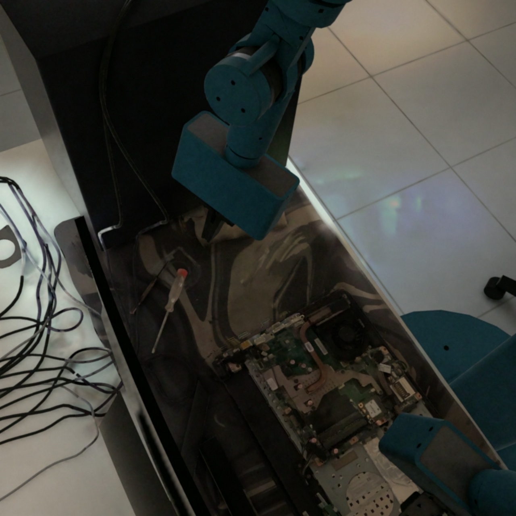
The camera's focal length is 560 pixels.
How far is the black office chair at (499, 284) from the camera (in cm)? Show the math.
Physical size ≈ 6.6 cm
Opposite edges: (498, 277), (502, 298)
Apparent size = √((502 - 498)² + (298 - 277)²) = 21 px
Depth = focal length × physical size / apparent size = 560 × 6.6 / 21 = 176.0 cm
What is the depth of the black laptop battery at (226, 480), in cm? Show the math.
Physical size ≈ 2.9 cm
Opposite edges: (217, 486), (236, 475)
Apparent size = √((236 - 217)² + (486 - 475)²) = 22 px
Depth = focal length × physical size / apparent size = 560 × 2.9 / 22 = 73.8 cm
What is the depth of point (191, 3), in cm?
58.0
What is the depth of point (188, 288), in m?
0.84
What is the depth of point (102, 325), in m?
0.80
